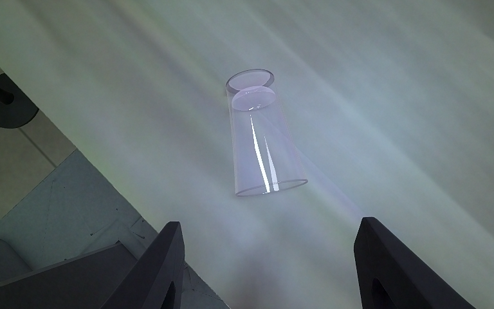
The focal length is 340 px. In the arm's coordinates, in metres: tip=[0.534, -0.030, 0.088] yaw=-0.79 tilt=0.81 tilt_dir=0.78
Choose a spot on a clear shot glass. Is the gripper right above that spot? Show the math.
Clear shot glass: at (282, 170)
Where the gripper would land: (258, 219)
Gap right in the picture ≈ 0.008 m
Gap up in the picture ≈ 0.021 m
Picture right, in the arm's axes = (cos(yaw), sin(yaw)) = (cos(-0.79), sin(-0.79)) = (0.704, -0.710)
Picture up, in the arm's axes = (-sin(yaw), cos(yaw)) = (0.710, 0.704)
Move = gap right × picture right + gap up × picture up = 0.008 × (0.704, -0.710) + 0.021 × (0.710, 0.704) = (0.021, 0.009) m
Target = tip + move = (0.534, -0.030) + (0.021, 0.009) = (0.555, -0.021) m
Length of the move = √(0.021² + 0.009²) = 0.023 m
Lined up (within 0.02 m)? 0.023 ≥ 0.02, so no
